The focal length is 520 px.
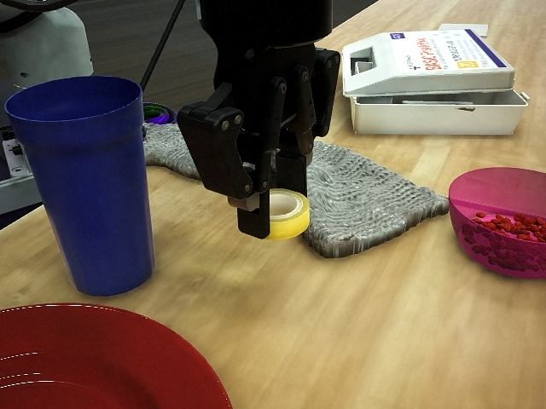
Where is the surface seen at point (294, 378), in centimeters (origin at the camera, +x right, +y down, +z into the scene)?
(1.4, 11.1, 33.3)

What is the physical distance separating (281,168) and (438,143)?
32.4cm

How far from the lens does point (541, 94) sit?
2.504 feet

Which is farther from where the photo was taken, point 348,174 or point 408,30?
point 408,30

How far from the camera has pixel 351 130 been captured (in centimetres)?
66.2

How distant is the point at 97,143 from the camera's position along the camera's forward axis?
0.329 meters

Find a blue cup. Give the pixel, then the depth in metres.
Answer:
(79,135), 0.321 metres

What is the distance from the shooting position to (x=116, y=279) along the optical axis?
392mm

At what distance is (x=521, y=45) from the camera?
98.6cm

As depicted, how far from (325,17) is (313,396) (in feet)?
0.725

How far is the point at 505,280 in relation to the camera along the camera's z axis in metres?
0.411

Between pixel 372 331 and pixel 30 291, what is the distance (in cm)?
26.3

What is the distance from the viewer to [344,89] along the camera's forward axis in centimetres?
66.1

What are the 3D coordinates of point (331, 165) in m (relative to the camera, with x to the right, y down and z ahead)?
(0.061, -0.041, 0.551)

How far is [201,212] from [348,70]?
1.090ft

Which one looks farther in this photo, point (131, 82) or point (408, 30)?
point (408, 30)

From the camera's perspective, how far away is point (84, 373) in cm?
33.0

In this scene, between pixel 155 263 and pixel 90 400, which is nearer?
pixel 90 400
